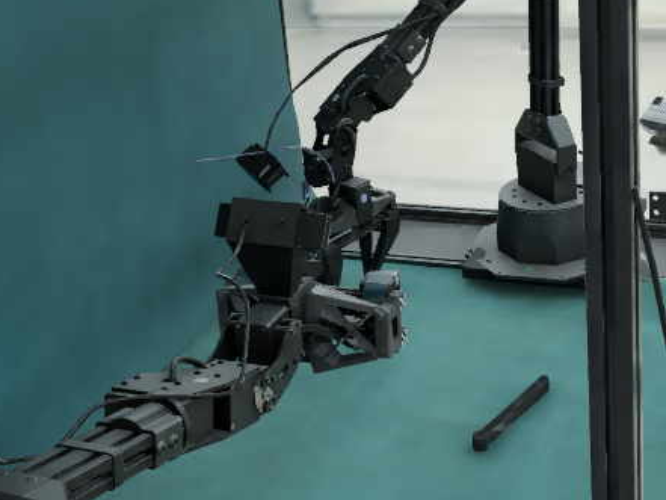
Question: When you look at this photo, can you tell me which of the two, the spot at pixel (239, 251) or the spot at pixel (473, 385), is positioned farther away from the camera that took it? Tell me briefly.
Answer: the spot at pixel (473, 385)

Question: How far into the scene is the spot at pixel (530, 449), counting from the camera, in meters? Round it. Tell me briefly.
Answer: Close to 1.4 meters.

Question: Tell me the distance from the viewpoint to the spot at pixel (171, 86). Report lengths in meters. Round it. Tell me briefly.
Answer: Looks like 1.7 meters.

